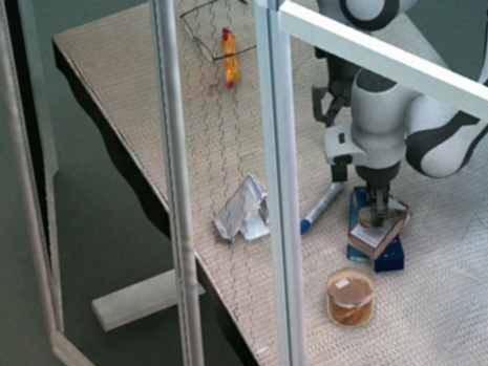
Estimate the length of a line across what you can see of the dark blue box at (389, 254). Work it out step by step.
Physical span ≈ 5.7 cm
Endpoints: (370, 260), (402, 251)
Apparent span = sqrt((402 - 370)^2 + (260 - 251)^2) = 33 px
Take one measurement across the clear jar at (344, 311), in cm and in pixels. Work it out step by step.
Physical span ≈ 7.6 cm
Endpoints: (327, 311), (373, 311)
Apparent span = 373 - 327 = 46 px
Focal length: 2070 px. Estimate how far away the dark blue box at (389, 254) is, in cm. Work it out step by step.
Distance = focal length * physical span / apparent span = 2070 * 5.7 / 33 = 357.5 cm
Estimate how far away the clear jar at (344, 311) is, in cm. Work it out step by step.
Distance = focal length * physical span / apparent span = 2070 * 7.6 / 46 = 342.0 cm
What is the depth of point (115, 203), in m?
4.503
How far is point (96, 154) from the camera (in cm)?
459.6
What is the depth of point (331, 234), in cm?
356.8
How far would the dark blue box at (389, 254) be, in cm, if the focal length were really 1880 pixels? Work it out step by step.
Distance = focal length * physical span / apparent span = 1880 * 5.7 / 33 = 324.7 cm
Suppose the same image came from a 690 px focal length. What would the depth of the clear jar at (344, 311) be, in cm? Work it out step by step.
Distance = focal length * physical span / apparent span = 690 * 7.6 / 46 = 114.0 cm
